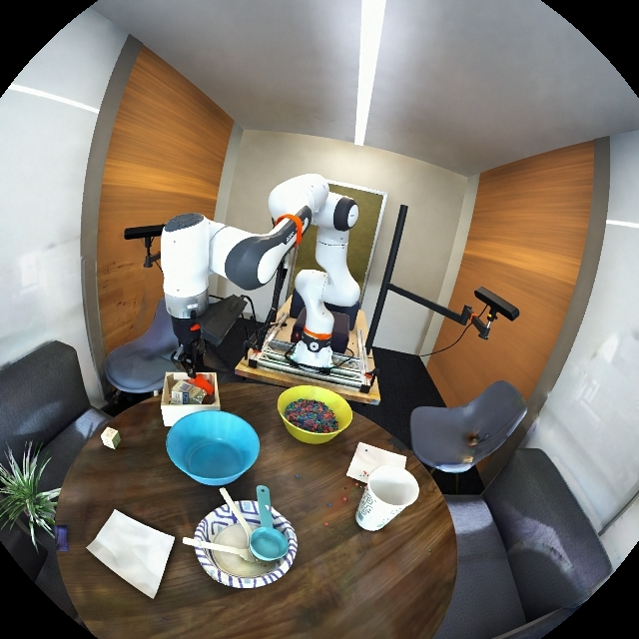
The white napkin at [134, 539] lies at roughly 24.2 centimeters from the camera.
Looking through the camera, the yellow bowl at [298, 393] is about 66.0 centimeters away.
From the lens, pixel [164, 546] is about 25.2 centimeters away.
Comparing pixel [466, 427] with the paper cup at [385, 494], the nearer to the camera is the paper cup at [385, 494].
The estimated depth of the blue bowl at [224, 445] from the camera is 49.9 centimeters.
